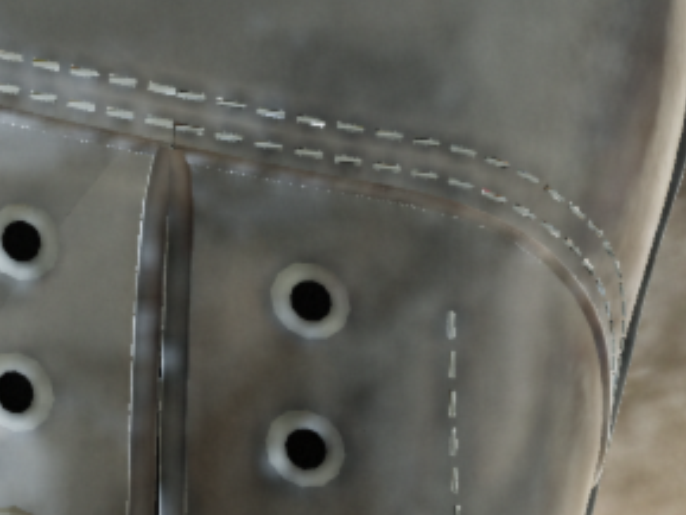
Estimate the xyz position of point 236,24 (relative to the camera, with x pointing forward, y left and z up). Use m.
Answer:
(0.142, 0.009, 0.020)

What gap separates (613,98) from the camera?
154 millimetres

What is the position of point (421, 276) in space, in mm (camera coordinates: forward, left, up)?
(147, -7, -2)

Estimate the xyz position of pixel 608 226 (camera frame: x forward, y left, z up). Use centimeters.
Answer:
(15.8, -2.6, 0.3)

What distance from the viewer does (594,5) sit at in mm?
150

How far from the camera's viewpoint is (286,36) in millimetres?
142

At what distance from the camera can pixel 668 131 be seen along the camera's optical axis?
6.47 inches

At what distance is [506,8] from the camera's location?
145 mm

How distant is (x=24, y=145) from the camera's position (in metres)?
0.144

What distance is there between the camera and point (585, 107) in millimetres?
152

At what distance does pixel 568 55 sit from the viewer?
14.9 cm

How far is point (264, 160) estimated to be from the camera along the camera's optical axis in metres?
0.144
